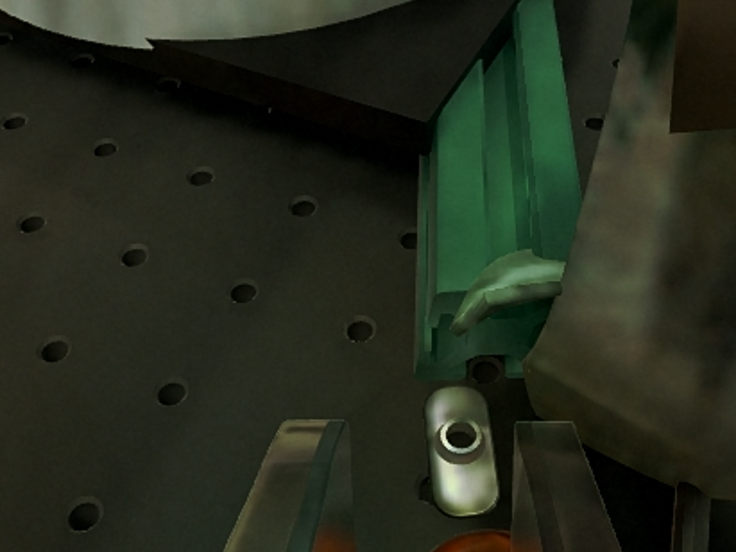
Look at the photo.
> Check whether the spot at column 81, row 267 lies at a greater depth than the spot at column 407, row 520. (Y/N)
Y.
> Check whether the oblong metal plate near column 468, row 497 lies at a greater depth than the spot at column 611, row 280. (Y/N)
Y.
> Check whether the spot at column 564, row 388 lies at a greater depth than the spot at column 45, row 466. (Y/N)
N.
